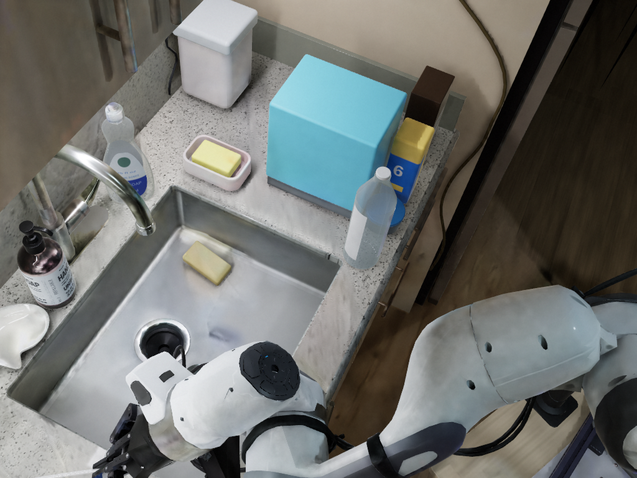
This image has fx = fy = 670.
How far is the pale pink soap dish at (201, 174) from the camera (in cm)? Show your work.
Physical size ≈ 14.0 cm
Edge pixels: (186, 148), (247, 176)
Size in pixels = sqrt((247 - 186)^2 + (176 - 148)^2) = 67 px
Distance = focal length * physical size / size in pixels = 670 * 14.0 / 67 = 140.0 cm
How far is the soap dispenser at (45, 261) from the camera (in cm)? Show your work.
Physical size ≈ 7.4 cm
Edge pixels: (22, 274), (63, 253)
Size in pixels = sqrt((63 - 22)^2 + (274 - 253)^2) = 46 px
Distance = focal length * physical size / size in pixels = 670 * 7.4 / 46 = 107.8 cm
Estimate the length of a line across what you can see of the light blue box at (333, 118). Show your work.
Physical size ≈ 27.9 cm
Edge pixels: (303, 199), (352, 71)
Size in pixels = sqrt((352 - 303)^2 + (199 - 71)^2) = 137 px
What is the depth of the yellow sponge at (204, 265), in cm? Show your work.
Physical size ≈ 5.5 cm
Edge pixels: (199, 272), (214, 253)
Size in pixels = sqrt((214 - 199)^2 + (272 - 253)^2) = 24 px
Distance = focal length * physical size / size in pixels = 670 * 5.5 / 24 = 153.5 cm
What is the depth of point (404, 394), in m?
0.692
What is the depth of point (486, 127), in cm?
152.8
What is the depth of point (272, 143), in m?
1.307
